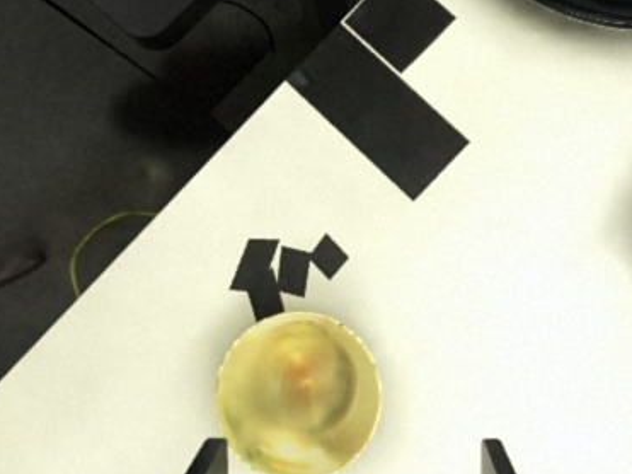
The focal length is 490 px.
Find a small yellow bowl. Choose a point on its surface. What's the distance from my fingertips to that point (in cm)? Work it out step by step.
Where the fingertips would meet: at (355, 440), depth: about 18.2 cm
Small yellow bowl: at (283, 418), depth: about 26.9 cm
Ahead = object depth - fingertip depth = 26.9 - 18.2 = 8.7 cm
Right of the fingertips: about -4.2 cm
Down from the fingertips: about 3.3 cm
Total distance = sqrt(ahead^2 + right^2 + down^2) = sqrt(8.7^2 + (-4.2)^2 + 3.3^2) = 10.2 cm
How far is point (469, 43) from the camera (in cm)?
30.1
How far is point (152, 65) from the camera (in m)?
1.093
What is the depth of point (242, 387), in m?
0.260
